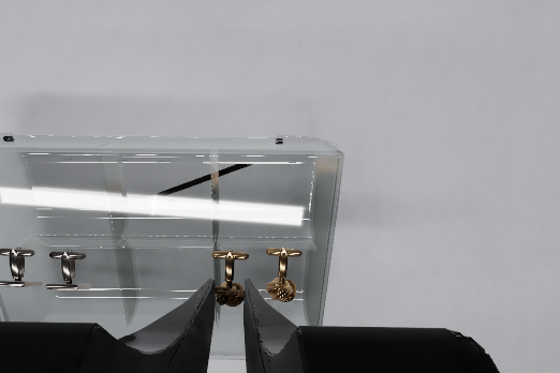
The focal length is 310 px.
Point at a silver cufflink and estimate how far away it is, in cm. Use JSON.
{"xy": [69, 269], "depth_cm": 14.7}
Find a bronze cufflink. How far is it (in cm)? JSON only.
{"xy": [222, 293], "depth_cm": 14.2}
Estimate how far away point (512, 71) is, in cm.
16.7
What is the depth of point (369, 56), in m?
0.164
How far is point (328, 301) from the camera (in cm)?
22.4
